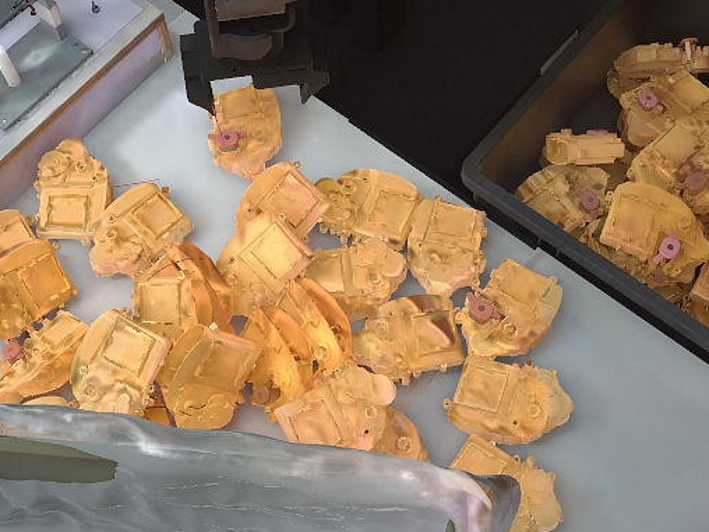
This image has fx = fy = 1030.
camera to the orange gearbox seen at [250, 117] distance pls
(in mm) Format: JSON
=> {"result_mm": 1060}
Is the spot at [558, 387] less than 430 millimetres out from the lens? Format: JSON
=> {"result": false}
By what amount is the spot at [510, 176] deeper than the spot at [672, 275], in mm? Format: JSON
=> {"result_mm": 160}
From this vantage point, how far off is the spot at [669, 126], in mm? Format: JSON
=> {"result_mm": 1061}
